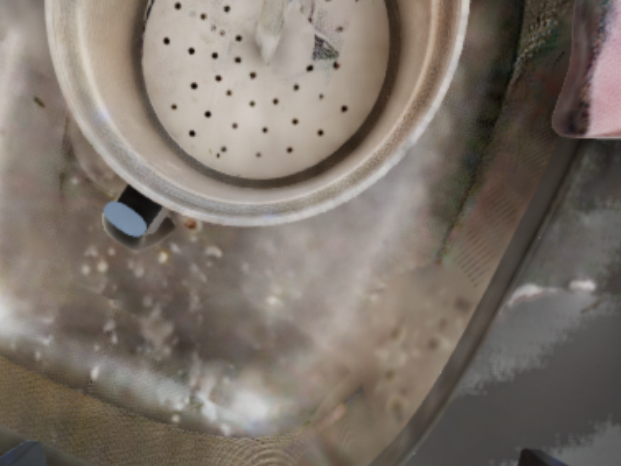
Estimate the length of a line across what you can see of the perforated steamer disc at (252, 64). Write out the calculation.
Actual span ≈ 11.8 cm
Opposite edges: (142, 64), (386, 64)
Span in the image = 386 − 142 = 244 px
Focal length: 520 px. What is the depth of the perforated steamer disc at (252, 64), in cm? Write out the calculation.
Distance = focal length × actual span ÷ span in the image = 520 × 11.8 ÷ 244 = 25.1 cm
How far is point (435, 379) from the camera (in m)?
0.254
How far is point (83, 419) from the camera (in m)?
0.311
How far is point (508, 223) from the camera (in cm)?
24.2
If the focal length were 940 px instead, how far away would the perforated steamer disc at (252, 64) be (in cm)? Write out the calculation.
Distance = focal length × actual span ÷ span in the image = 940 × 11.8 ÷ 244 = 45.5 cm
